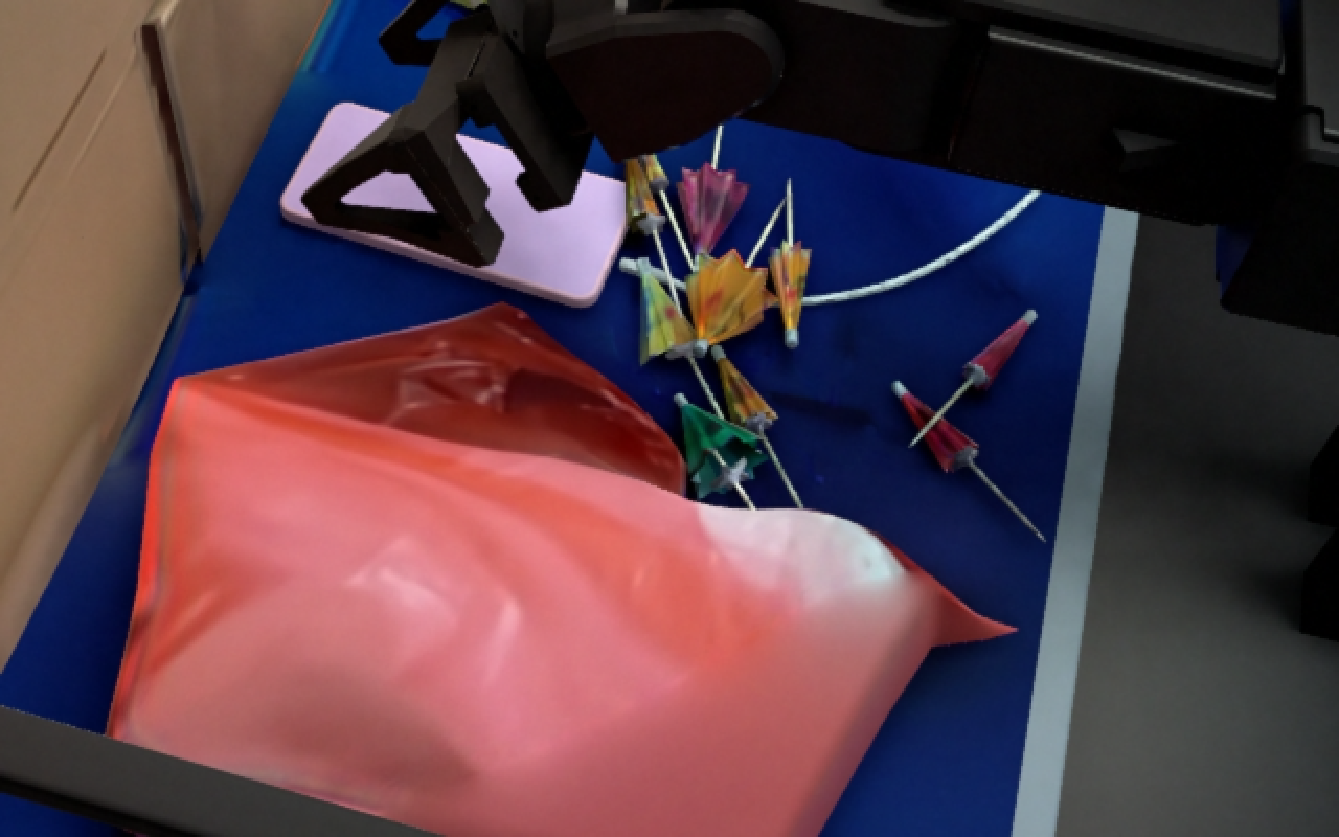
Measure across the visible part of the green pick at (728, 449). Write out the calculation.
True size: about 3.2 cm
Opposite edges: (686, 457), (761, 443)
Apparent size = sqrt((761 - 686)^2 + (457 - 443)^2) = 76 px
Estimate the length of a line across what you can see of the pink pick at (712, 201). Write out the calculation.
True size: about 2.9 cm
Opposite edges: (683, 182), (734, 216)
Apparent size = sqrt((734 - 683)^2 + (216 - 182)^2) = 61 px
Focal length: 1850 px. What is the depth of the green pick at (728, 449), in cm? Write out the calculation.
Depth = focal length * true size / apparent size = 1850 * 3.2 / 76 = 77.9 cm
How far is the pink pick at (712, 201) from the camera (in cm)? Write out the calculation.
Depth = focal length * true size / apparent size = 1850 * 2.9 / 61 = 88.0 cm
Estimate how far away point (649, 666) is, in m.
0.68
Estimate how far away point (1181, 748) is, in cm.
128.2
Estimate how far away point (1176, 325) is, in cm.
146.9
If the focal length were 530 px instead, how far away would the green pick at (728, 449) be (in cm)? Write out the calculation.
Depth = focal length * true size / apparent size = 530 * 3.2 / 76 = 22.3 cm
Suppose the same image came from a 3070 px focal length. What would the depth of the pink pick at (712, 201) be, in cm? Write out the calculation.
Depth = focal length * true size / apparent size = 3070 * 2.9 / 61 = 146.0 cm
